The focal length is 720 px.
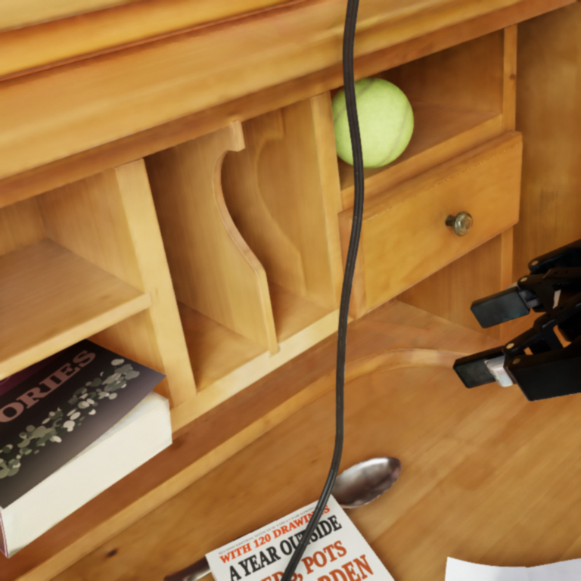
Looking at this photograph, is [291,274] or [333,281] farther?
[291,274]

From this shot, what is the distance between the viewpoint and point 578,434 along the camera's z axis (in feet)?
2.029

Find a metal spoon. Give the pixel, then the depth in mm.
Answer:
[350,496], 588 mm

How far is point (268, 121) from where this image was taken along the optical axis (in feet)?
1.657

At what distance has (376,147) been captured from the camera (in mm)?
505

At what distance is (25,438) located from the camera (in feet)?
1.325

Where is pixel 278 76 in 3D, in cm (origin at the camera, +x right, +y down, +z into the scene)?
(-0.6, -10.8, 36.6)

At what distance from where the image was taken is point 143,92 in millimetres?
320

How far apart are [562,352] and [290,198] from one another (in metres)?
0.214

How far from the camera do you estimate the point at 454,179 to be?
562 mm

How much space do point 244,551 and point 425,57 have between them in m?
0.444

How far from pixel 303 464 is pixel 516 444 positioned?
0.599 ft

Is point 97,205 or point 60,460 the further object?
point 97,205

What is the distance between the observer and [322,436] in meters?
0.658

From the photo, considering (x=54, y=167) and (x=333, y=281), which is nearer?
(x=54, y=167)

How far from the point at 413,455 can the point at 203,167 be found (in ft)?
1.030

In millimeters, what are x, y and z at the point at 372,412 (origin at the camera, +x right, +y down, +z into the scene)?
(77, 114, 679)

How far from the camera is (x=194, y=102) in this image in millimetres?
338

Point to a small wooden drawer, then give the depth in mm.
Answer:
(397, 234), 536 mm

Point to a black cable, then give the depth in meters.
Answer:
(327, 488), 0.519 meters
